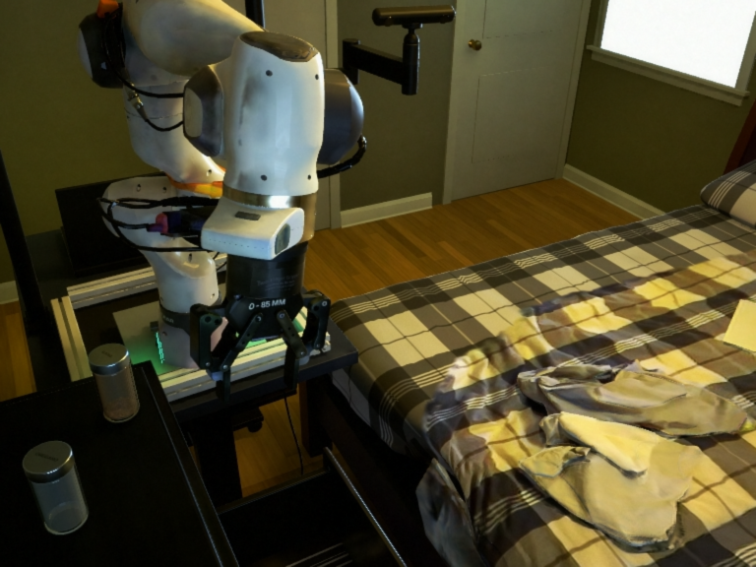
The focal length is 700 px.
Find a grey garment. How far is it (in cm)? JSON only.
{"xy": [637, 392], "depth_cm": 167.3}
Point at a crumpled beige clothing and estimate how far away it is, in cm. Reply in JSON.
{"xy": [589, 483], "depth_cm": 144.0}
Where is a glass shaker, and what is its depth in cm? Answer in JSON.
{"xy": [57, 495], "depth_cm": 67.5}
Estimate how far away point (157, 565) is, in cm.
67.8
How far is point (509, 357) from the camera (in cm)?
190.0
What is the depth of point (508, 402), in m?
1.740
